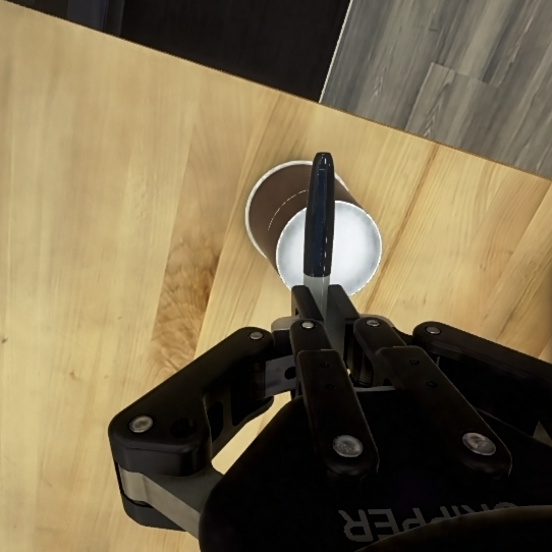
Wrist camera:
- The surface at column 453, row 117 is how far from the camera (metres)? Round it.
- about 1.15 m
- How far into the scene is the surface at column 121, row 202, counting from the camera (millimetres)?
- about 294 mm
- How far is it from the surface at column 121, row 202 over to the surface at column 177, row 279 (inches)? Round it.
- about 3 in
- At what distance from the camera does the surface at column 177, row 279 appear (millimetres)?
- about 321 mm
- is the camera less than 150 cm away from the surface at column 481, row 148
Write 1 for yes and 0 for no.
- 1
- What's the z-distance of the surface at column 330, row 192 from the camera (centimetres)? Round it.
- about 15 cm
